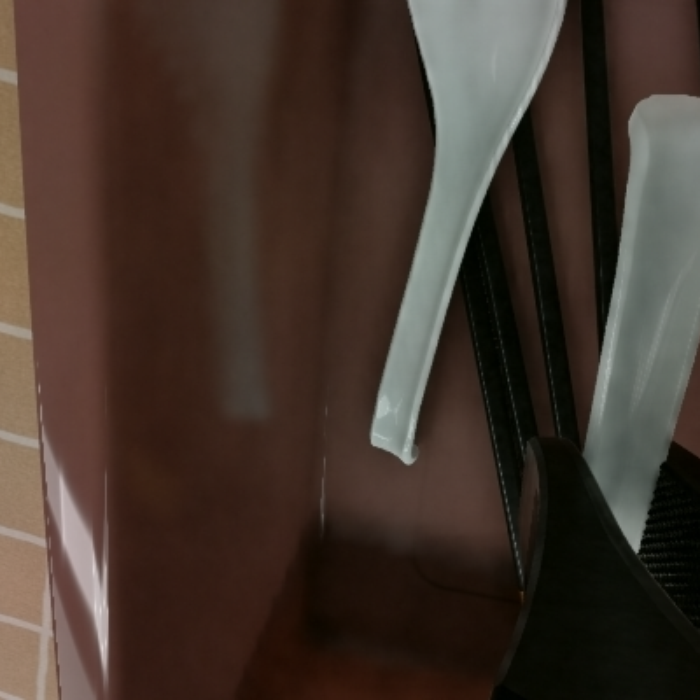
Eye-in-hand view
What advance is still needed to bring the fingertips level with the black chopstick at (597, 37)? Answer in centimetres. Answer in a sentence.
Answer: Depth-wise, along the approach, the black chopstick at (597, 37) lies in front of the fingers by 7 cm.
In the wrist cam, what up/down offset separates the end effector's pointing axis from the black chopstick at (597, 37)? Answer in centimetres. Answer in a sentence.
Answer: According to the wrist camera, the black chopstick at (597, 37) sits relative to the claw's center line at 7 cm up.
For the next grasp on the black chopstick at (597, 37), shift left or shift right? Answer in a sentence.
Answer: The side of the gripper that the black chopstick at (597, 37) is on is the right.
